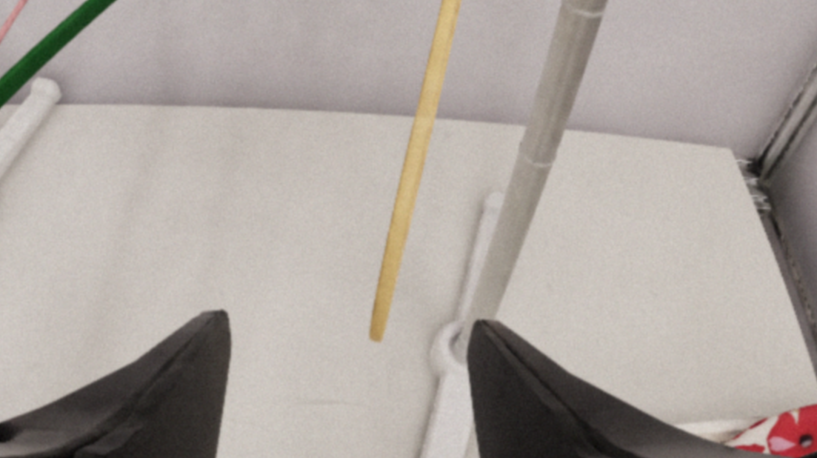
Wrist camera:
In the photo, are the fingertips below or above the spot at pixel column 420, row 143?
Below.
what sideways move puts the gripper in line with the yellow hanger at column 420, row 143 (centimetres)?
1.9 centimetres to the right.
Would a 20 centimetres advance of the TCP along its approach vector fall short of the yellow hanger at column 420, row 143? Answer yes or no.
No.
